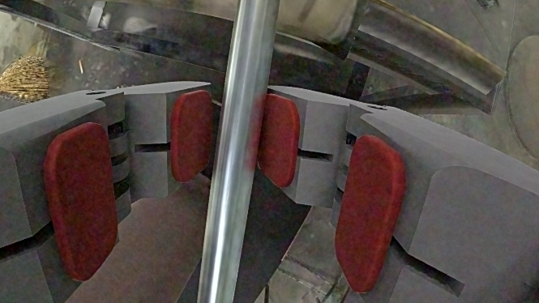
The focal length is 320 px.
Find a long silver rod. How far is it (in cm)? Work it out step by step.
Location: (224, 229)
Endpoints: (210, 184), (251, 190)
Apparent size = sqrt((251 - 210)^2 + (190 - 184)^2) = 41 px
Real size ≈ 1.5 cm
Distance from the camera = focal length * real size / apparent size = 320 * 1.5 / 41 = 11.7 cm
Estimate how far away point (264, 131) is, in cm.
11.9
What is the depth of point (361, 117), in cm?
6.7
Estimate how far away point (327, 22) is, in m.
0.201
